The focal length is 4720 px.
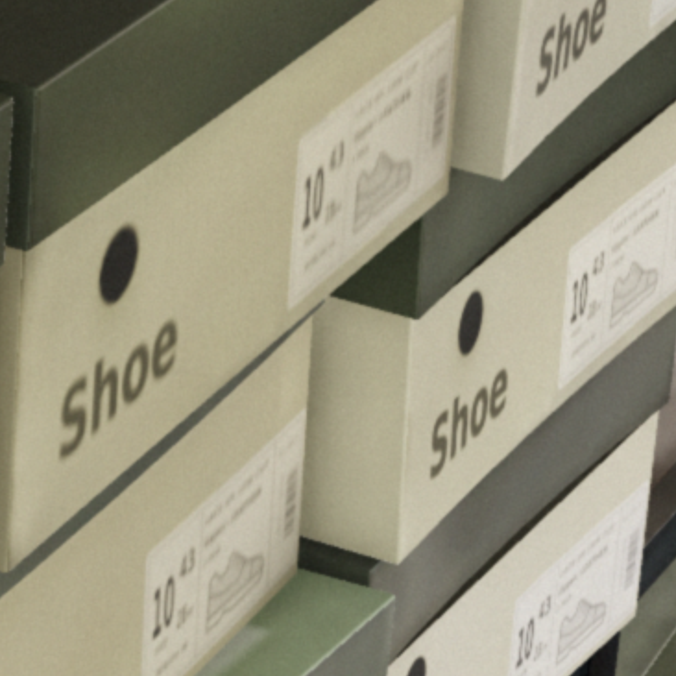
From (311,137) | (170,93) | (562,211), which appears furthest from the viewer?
(562,211)

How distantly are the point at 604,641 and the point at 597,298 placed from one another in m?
0.153

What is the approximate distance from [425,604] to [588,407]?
0.117 m

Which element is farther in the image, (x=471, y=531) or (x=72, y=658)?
(x=471, y=531)

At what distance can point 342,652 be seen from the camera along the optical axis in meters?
1.283

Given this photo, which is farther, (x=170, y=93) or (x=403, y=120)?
(x=403, y=120)

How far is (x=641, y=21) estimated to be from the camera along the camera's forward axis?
1.361 meters

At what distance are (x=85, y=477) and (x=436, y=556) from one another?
304mm

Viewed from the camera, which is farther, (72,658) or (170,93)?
(72,658)

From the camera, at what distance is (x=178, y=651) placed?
48.94 inches

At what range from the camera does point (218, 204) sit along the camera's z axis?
1115 millimetres

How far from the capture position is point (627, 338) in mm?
1461

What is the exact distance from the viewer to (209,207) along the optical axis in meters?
1.110

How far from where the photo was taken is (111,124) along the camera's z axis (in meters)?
1.038

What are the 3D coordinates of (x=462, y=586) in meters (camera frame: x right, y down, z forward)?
(0.037, 0.073, 1.395)

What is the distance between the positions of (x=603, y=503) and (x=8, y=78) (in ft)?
1.748

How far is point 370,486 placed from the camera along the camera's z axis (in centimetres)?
131.3

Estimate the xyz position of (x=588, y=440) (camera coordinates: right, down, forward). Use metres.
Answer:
(0.078, 0.032, 1.465)

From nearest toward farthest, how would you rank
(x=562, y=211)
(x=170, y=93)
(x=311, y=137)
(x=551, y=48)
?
(x=170, y=93), (x=311, y=137), (x=551, y=48), (x=562, y=211)

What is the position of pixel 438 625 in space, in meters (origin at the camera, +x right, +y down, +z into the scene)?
(0.030, 0.085, 1.392)

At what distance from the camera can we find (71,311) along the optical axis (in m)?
1.047

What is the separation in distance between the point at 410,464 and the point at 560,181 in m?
0.110

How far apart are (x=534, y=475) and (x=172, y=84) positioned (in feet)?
1.281
